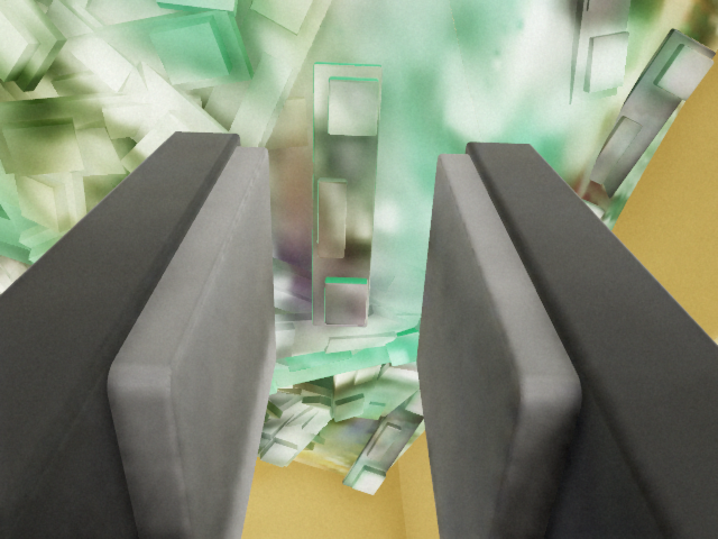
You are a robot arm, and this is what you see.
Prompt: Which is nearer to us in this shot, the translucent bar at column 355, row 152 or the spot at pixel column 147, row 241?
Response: the spot at pixel column 147, row 241

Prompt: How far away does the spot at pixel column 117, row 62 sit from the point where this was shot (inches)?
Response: about 2.8 inches

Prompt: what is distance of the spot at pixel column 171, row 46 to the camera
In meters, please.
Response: about 0.069 meters

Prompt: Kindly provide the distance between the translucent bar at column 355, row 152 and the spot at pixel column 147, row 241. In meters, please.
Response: about 0.046 meters

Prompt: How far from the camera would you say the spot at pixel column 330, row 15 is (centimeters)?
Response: about 7.8 centimeters

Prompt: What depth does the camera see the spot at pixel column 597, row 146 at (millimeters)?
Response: about 104 millimeters

